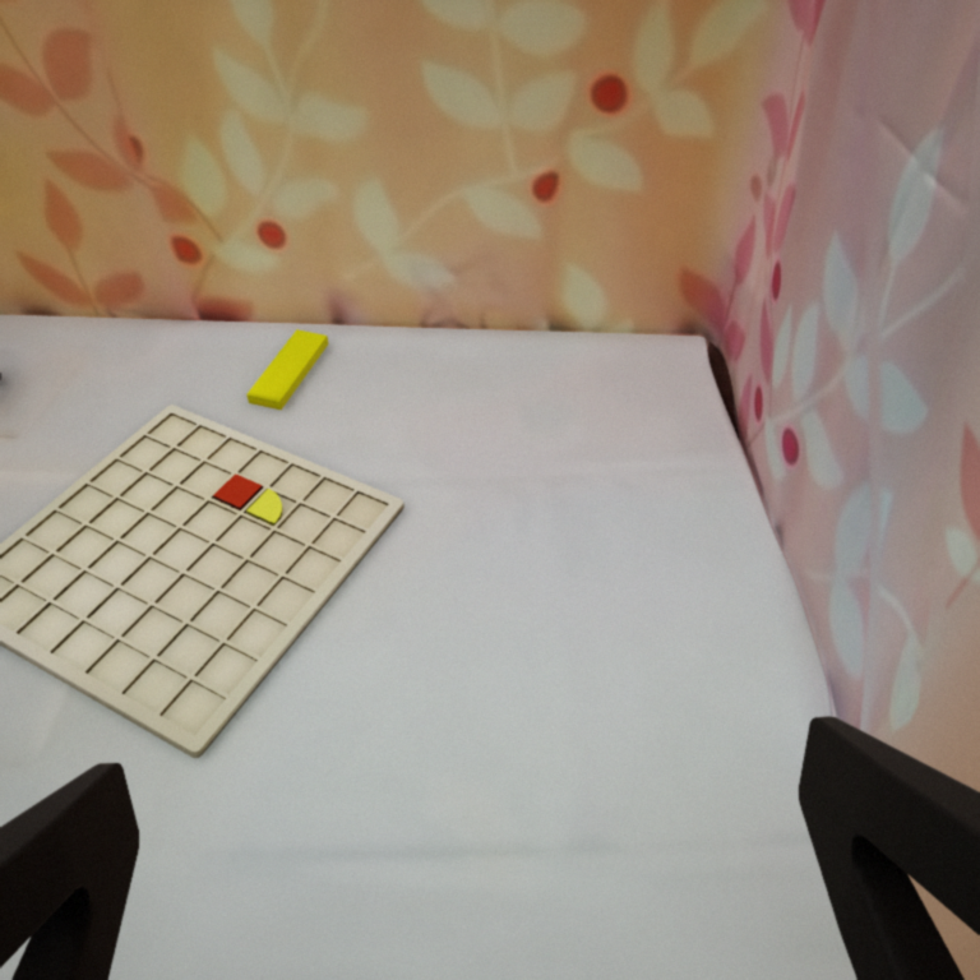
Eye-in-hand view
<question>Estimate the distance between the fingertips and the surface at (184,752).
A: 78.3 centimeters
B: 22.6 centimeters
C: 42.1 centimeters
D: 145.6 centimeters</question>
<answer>C</answer>
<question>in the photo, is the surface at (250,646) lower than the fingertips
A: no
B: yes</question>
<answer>A</answer>
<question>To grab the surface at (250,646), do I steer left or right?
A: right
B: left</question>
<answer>B</answer>
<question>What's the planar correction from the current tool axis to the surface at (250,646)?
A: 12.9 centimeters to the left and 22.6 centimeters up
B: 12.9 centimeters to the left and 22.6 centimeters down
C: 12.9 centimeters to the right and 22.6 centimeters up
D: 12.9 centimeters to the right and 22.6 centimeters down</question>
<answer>B</answer>
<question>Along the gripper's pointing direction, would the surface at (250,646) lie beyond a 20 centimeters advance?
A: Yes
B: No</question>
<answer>A</answer>
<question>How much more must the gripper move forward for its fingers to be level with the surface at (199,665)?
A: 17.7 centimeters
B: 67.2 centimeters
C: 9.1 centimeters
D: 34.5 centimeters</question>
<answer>D</answer>
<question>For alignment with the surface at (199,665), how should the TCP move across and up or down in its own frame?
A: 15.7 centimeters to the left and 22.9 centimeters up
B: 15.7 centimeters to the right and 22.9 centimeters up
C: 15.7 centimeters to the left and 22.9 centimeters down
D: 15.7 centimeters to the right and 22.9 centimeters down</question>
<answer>C</answer>
